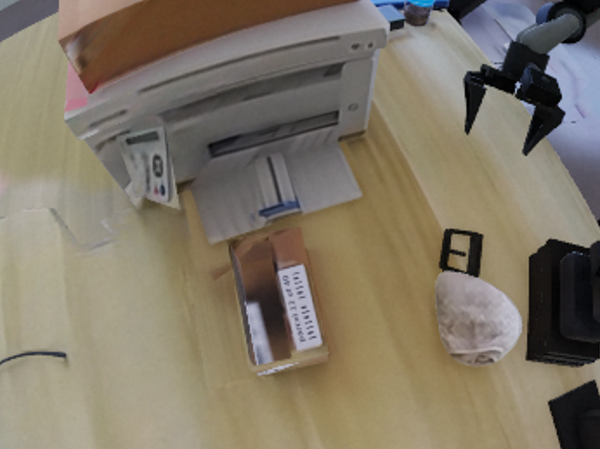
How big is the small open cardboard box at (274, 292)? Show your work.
True size ~ 17.1 cm
Opposite edges: (262, 232), (290, 369)
Apparent size = sqrt((290 - 262)**2 + (369 - 232)**2) = 140 px
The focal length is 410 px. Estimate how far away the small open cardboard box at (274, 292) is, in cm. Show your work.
Distance from the camera = focal length * true size / apparent size = 410 * 17.1 / 140 = 50.1 cm
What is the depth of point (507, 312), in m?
0.492
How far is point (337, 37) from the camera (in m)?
0.410
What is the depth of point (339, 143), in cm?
62.3
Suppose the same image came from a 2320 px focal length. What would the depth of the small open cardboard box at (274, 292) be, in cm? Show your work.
Distance from the camera = focal length * true size / apparent size = 2320 * 17.1 / 140 = 283.4 cm
